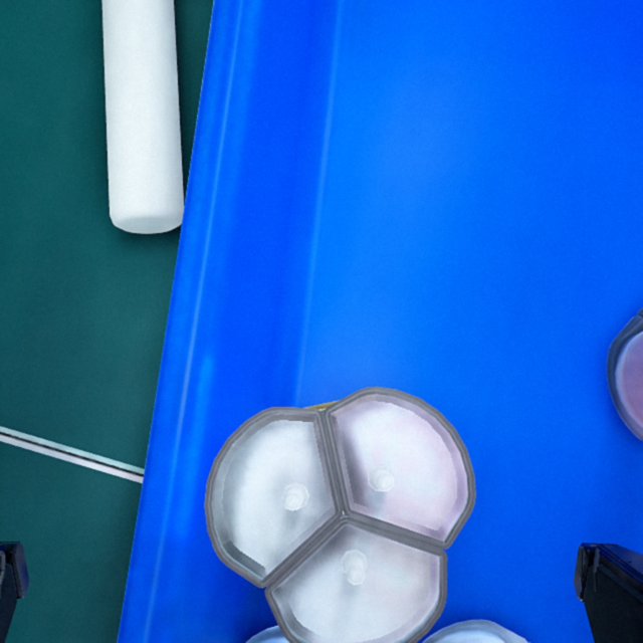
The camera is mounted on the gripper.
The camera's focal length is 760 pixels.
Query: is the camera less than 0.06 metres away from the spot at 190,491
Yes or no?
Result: No.
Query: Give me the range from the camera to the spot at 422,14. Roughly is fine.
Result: About 0.17 metres.
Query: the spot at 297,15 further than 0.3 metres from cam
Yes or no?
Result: No.
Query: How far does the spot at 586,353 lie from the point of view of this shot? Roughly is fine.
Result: About 0.16 metres.
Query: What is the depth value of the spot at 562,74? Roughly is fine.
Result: About 0.17 metres.
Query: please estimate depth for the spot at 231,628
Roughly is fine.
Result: About 0.15 metres.
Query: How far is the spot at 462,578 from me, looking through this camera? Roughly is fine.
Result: About 0.15 metres.
